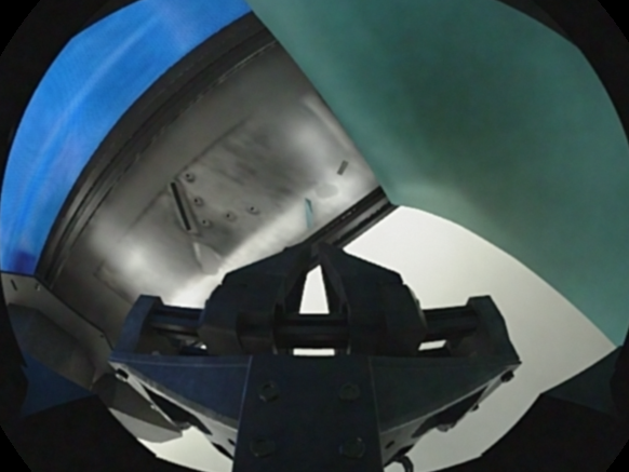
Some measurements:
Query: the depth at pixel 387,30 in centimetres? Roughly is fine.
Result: Pixel 387,30 sits 8 cm from the camera.
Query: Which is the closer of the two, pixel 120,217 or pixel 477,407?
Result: Comparing pixel 120,217 with pixel 477,407, the nearer to the camera is pixel 477,407.
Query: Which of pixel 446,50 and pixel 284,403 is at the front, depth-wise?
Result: Looking at pixel 446,50 and pixel 284,403, what sits nearer the lens is pixel 284,403.
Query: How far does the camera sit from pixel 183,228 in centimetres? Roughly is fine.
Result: Seen from the camera, pixel 183,228 lies at a depth of 19 cm.
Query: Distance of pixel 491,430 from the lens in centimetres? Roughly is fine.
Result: Pixel 491,430 lies at roughly 19 cm from the camera.
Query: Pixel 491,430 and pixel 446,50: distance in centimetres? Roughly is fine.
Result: The actual distance between pixel 491,430 and pixel 446,50 is close to 37 cm.
